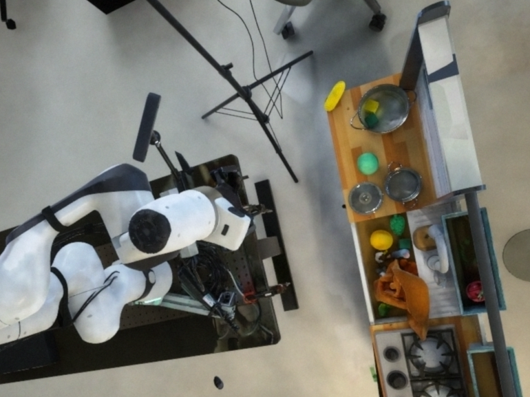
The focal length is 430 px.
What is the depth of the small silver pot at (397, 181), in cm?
122.9
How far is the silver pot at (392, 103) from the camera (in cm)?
120.9
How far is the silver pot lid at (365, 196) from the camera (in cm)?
129.0
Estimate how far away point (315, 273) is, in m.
1.966
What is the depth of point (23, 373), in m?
1.739
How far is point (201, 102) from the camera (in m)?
2.109
